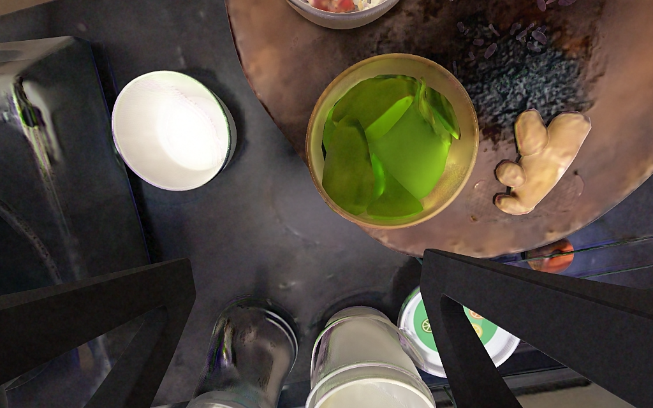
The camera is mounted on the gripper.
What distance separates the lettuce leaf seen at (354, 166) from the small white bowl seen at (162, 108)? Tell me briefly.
roughly 23.5 cm

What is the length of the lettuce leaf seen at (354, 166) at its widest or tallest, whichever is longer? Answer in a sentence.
It comes to about 6.2 cm.

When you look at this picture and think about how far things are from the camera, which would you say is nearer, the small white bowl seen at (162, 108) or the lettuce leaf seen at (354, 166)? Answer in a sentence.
The nearer one is the lettuce leaf.

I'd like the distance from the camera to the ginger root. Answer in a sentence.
It's about 21.4 cm away.

